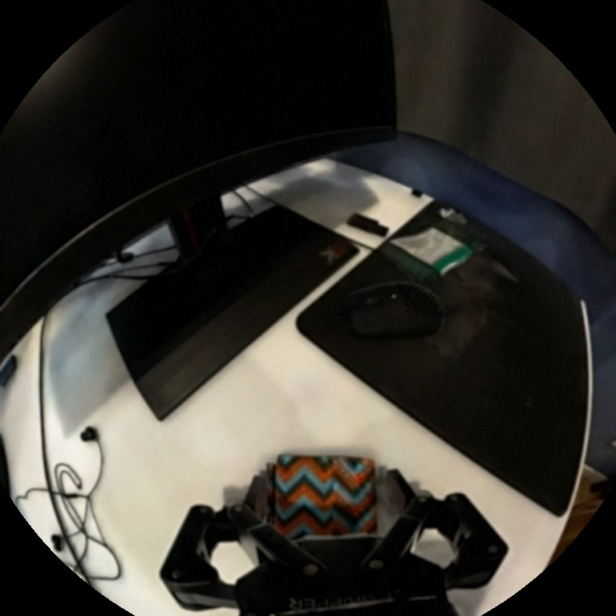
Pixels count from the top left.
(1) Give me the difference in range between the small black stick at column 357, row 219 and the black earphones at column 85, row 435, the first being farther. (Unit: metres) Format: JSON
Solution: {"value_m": 0.201}
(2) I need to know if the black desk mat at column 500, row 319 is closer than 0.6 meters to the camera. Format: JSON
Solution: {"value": true}
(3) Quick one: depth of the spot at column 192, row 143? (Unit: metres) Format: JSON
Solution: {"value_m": 0.120}
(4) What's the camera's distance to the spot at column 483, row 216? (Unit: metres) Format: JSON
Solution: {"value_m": 0.427}
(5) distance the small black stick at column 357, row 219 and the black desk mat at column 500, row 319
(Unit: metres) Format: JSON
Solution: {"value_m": 0.251}
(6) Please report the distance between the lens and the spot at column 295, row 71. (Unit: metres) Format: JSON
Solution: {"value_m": 0.135}
